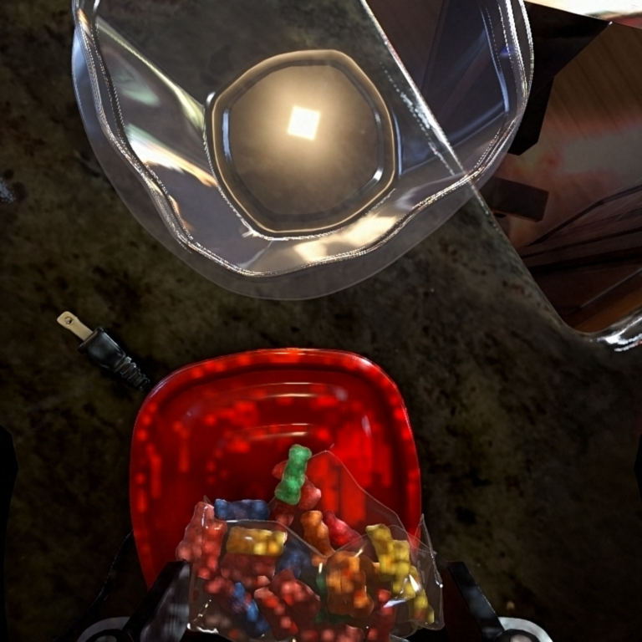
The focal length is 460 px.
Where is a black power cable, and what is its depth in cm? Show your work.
Pixel: (109, 359)
Opposite edges: (98, 364), (113, 341)
Size in the image = √((113 - 98)² + (364 - 341)²) = 27 px
Actual size ≈ 1.4 cm
Depth = focal length · actual size / size in the image = 460 · 1.4 / 27 = 23.9 cm
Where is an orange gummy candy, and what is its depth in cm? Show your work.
Pixel: (313, 527)
Opposite edges: (303, 537), (328, 530)
Size in the image = √((328 - 303)² + (537 - 530)²) = 26 px
Actual size ≈ 1.3 cm
Depth = focal length · actual size / size in the image = 460 · 1.3 / 26 = 23.0 cm
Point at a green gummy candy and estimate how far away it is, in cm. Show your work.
Pixel: (287, 495)
Opposite edges: (285, 501), (303, 446)
Size in the image = √((303 - 285)² + (501 - 446)²) = 58 px
Actual size ≈ 2.9 cm
Depth = focal length · actual size / size in the image = 460 · 2.9 / 58 = 23.0 cm
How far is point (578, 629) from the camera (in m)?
0.271
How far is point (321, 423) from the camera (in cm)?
25.9
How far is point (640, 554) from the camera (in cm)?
27.1
